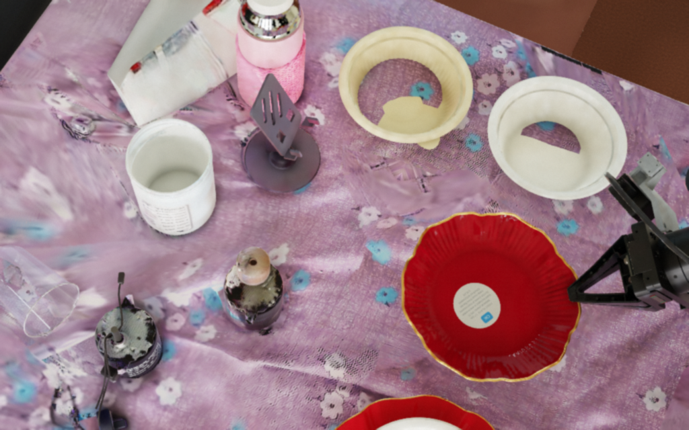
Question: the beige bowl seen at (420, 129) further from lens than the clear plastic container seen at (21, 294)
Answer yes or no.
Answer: yes

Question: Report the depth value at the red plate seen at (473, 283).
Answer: Its depth is about 101.2 cm.

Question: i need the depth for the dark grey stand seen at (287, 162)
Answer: Estimated at 114.5 cm.

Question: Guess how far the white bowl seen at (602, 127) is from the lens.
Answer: It's roughly 116.3 cm from the lens.

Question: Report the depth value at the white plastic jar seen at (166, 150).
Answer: It's about 110.5 cm away.

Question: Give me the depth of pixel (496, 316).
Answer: I'd estimate 100.1 cm.

